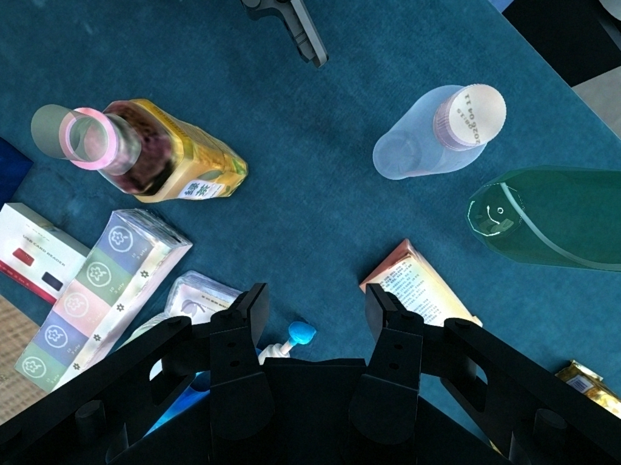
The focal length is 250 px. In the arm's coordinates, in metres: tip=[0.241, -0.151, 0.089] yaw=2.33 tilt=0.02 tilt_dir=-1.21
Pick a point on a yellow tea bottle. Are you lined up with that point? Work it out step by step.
Yellow tea bottle: at (130, 160)
Spot straight below the gripper: (320, 242)
Gap right in the image ~ -0.113 m
Gap up in the image ~ 0.083 m
Image right, in the arm's axes = (cos(yaw), sin(yaw)) = (cos(2.33), sin(2.33)) = (-0.688, 0.725)
Image up, in the arm's axes = (-sin(yaw), cos(yaw)) = (-0.725, -0.688)
Move = gap right * image right + gap up * image up = -0.113 * (-0.688, 0.725) + 0.083 * (-0.725, -0.688) = (0.018, -0.139) m
Target = tip + move = (0.241, -0.151) + (0.018, -0.139) = (0.259, -0.290) m
Distance to move = sqrt(0.018**2 + (-0.139)**2) = 0.140 m
Lined up (within 0.02 m)? 0.140 >= 0.02, so no
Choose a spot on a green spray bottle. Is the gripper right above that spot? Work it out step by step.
Green spray bottle: at (530, 201)
Spot straight below the gripper: (320, 242)
Gap right in the image ~ 0.174 m
Gap up in the image ~ 0.053 m
Image right, in the arm's axes = (cos(yaw), sin(yaw)) = (cos(2.33), sin(2.33)) = (-0.688, 0.725)
Image up, in the arm's axes = (-sin(yaw), cos(yaw)) = (-0.725, -0.688)
Move = gap right * image right + gap up * image up = 0.174 * (-0.688, 0.725) + 0.053 * (-0.725, -0.688) = (-0.158, 0.090) m
Target = tip + move = (0.241, -0.151) + (-0.158, 0.090) = (0.083, -0.061) m
Distance to move = sqrt((-0.158)**2 + 0.090**2) = 0.182 m
Lined up (within 0.02 m)? 0.182 >= 0.02, so no
